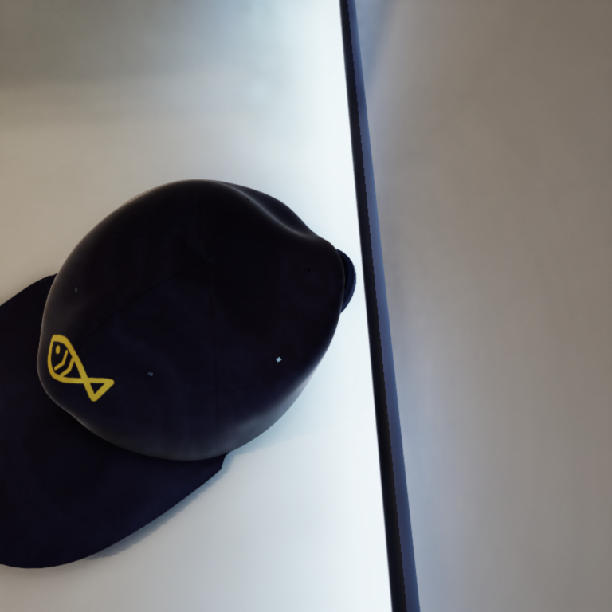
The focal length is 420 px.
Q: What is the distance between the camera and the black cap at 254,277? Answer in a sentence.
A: The black cap at 254,277 sits about 22.9 cm away.
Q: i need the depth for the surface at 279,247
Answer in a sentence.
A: That's 24.6 cm.
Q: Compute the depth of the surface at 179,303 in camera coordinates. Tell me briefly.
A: Depth: 20.1 cm.
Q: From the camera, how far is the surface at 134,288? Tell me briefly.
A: Around 19.4 cm.
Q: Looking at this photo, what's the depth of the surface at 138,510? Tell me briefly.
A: Depth: 23.6 cm.
